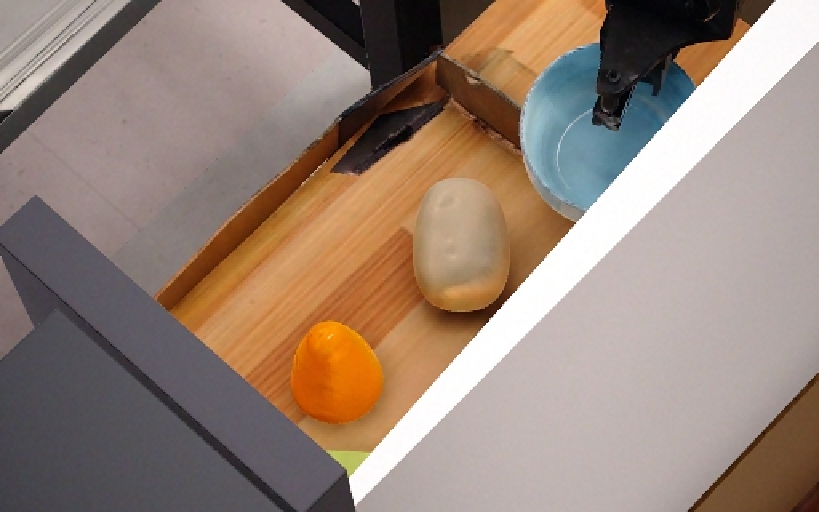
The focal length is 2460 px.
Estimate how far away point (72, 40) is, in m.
1.066
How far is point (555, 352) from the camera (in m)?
0.596
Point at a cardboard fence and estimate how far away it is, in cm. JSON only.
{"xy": [271, 194], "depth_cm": 102.5}
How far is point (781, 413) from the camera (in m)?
0.841
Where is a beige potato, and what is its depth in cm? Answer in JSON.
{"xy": [453, 263], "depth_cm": 98.2}
